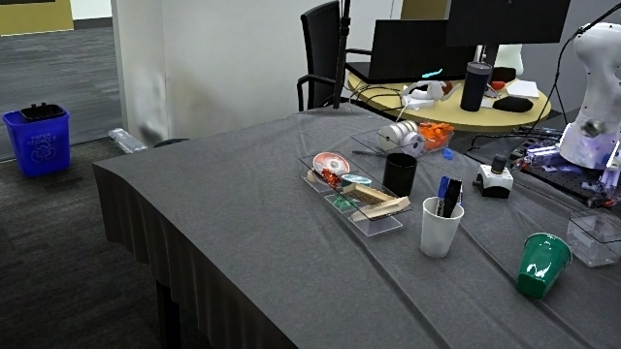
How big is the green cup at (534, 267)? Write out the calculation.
Real size ≈ 14.3 cm
Opposite edges: (517, 289), (558, 238)
Apparent size = √((558 - 517)² + (289 - 238)²) = 65 px
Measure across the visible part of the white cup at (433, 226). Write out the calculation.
Real size ≈ 7.3 cm
Opposite edges: (422, 223), (455, 233)
Apparent size = √((455 - 422)² + (233 - 223)²) = 34 px
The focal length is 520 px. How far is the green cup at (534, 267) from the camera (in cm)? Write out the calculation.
Depth = focal length · real size / apparent size = 520 · 14.3 / 65 = 114.4 cm
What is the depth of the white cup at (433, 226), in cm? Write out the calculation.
Depth = focal length · real size / apparent size = 520 · 7.3 / 34 = 111.6 cm
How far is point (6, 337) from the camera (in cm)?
178.7
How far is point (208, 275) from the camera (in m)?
1.128
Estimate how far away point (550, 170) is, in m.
1.561
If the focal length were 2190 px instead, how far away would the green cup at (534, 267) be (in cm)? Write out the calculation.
Depth = focal length · real size / apparent size = 2190 · 14.3 / 65 = 481.8 cm
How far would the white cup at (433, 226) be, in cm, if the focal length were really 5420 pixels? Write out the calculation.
Depth = focal length · real size / apparent size = 5420 · 7.3 / 34 = 1163.7 cm
